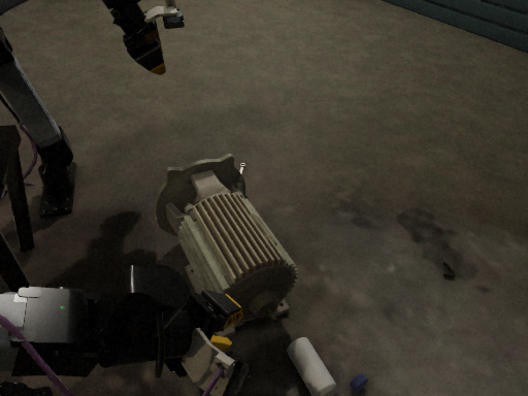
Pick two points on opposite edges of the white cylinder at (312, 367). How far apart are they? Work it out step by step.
Physical size ≈ 4.3 cm
Endpoints: (300, 376), (322, 362)
Apparent size = √((322 - 300)² + (376 - 362)²) = 26 px
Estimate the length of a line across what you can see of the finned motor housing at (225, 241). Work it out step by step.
Physical size ≈ 15.0 cm
Endpoints: (189, 261), (263, 222)
Apparent size = √((263 - 189)² + (261 - 222)²) = 84 px
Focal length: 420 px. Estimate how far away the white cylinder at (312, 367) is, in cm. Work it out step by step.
Distance from the camera = focal length × physical size / apparent size = 420 × 4.3 / 26 = 69.5 cm
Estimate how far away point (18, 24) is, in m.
1.88
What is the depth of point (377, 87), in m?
1.61
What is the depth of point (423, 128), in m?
1.39
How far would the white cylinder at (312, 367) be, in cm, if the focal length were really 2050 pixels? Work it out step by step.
Distance from the camera = focal length × physical size / apparent size = 2050 × 4.3 / 26 = 339.0 cm
